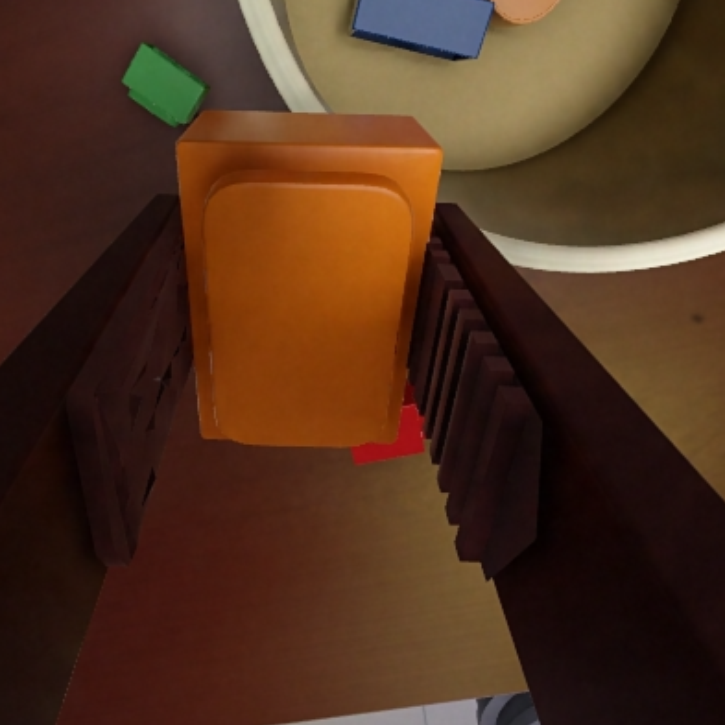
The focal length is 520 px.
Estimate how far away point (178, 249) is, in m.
0.065
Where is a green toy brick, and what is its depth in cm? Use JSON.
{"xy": [176, 106], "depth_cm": 23.2}
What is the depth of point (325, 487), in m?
0.330
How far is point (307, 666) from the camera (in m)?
0.395
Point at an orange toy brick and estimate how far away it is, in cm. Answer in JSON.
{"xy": [325, 340], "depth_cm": 6.9}
